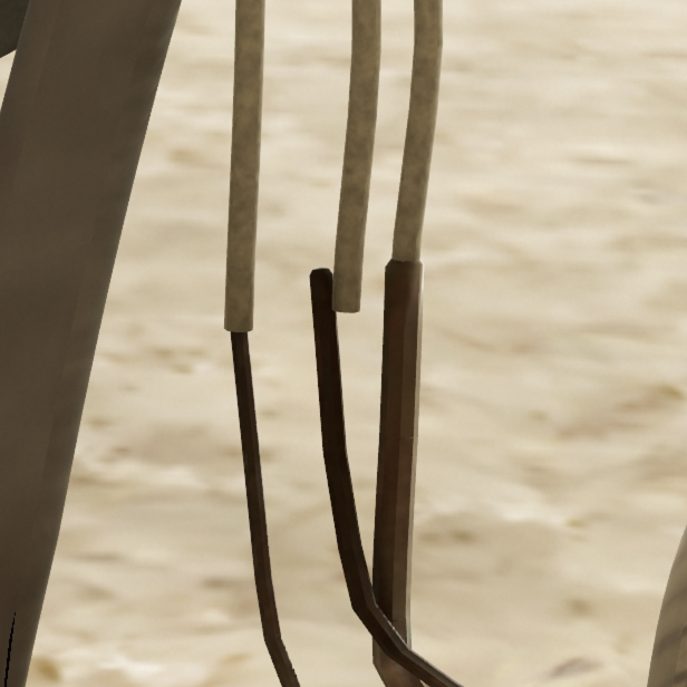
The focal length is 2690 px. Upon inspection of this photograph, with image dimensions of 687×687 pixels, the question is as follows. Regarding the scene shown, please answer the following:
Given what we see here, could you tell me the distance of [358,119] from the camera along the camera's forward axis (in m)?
0.546

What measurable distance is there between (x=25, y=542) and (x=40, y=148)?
5.4cm

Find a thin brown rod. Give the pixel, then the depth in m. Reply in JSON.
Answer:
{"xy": [410, 309], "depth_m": 0.560}

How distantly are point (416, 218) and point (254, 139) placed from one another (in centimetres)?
3.9

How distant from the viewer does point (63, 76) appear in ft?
1.215

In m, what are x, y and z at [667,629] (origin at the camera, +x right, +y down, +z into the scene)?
(0.075, 0.066, 0.620)

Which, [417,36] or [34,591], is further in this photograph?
[417,36]

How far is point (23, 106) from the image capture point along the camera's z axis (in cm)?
37.0

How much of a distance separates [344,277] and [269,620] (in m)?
0.073

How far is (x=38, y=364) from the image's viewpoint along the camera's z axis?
1.213ft

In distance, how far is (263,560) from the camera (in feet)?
1.817

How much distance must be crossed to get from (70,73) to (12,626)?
77 millimetres

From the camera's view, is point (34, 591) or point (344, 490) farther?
point (344, 490)

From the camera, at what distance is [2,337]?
0.370 meters

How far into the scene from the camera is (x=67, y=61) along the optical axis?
37.0cm

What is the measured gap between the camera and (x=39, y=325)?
0.370 metres

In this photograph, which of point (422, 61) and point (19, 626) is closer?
point (19, 626)

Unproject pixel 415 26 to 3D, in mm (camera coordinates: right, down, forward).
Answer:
(15, -65, 552)
